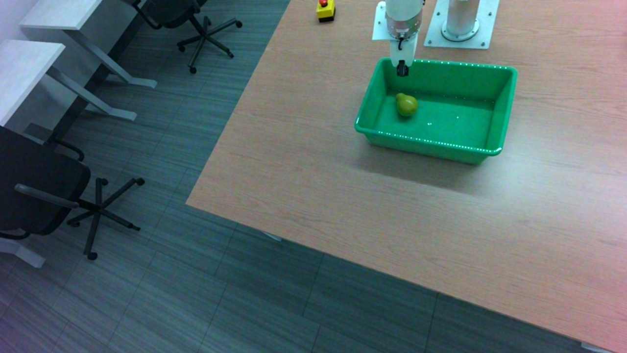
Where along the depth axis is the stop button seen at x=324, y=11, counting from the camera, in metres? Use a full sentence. From the lens, the stop button seen at x=324, y=11 is about 1.31 meters away.
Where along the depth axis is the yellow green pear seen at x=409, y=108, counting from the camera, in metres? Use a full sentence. From the lens, the yellow green pear seen at x=409, y=108 is about 0.99 meters away.
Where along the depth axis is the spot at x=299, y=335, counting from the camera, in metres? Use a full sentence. From the lens, the spot at x=299, y=335 is about 1.55 meters away.
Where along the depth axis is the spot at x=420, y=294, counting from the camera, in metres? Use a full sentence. From the lens, the spot at x=420, y=294 is about 1.47 meters away.
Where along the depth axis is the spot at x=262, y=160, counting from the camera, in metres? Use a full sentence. From the lens, the spot at x=262, y=160 is about 1.14 meters away.
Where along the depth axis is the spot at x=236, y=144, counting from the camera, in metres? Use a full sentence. From the lens, the spot at x=236, y=144 is about 1.21 meters away.
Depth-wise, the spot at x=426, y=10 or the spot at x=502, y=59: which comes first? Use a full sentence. Checking the spot at x=426, y=10 against the spot at x=502, y=59, the one with less depth is the spot at x=502, y=59.
